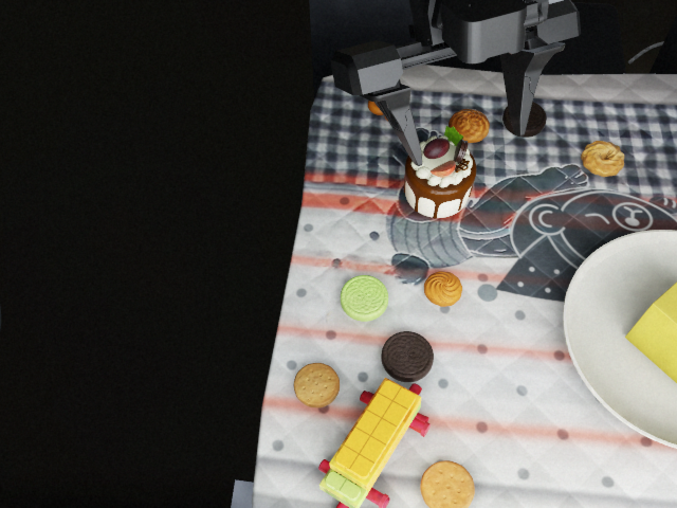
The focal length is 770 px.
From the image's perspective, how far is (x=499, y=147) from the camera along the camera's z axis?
0.756 meters

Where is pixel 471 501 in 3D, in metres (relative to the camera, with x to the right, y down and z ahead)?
(0.099, 0.184, 0.578)

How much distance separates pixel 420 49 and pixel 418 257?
0.623 ft

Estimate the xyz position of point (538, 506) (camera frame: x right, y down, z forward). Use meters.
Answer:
(0.150, 0.189, 0.582)

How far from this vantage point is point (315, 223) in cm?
71.3

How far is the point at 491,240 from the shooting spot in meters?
0.702

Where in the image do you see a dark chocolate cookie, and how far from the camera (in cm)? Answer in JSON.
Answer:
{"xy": [415, 360], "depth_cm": 63.1}

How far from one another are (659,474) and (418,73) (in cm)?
44.6

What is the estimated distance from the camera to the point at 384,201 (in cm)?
72.5

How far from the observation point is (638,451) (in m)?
0.602

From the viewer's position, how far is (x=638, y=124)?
0.770m

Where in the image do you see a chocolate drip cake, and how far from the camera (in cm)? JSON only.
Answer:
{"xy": [436, 191], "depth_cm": 67.9}

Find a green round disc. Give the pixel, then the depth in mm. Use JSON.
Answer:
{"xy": [369, 304], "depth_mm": 658}

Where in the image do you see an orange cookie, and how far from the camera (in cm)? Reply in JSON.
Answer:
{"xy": [440, 288], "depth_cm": 66.4}

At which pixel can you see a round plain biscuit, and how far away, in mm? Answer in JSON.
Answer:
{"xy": [310, 392], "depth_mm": 622}

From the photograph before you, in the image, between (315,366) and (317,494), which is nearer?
(317,494)

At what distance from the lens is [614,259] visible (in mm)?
671

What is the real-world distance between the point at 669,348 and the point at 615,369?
0.045 m

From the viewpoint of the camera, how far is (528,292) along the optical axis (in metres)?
0.674

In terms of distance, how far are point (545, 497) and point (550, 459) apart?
0.030 m

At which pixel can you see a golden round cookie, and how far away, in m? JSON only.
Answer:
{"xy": [435, 482], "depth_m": 0.584}

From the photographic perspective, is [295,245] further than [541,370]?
Yes

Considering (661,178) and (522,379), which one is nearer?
(522,379)
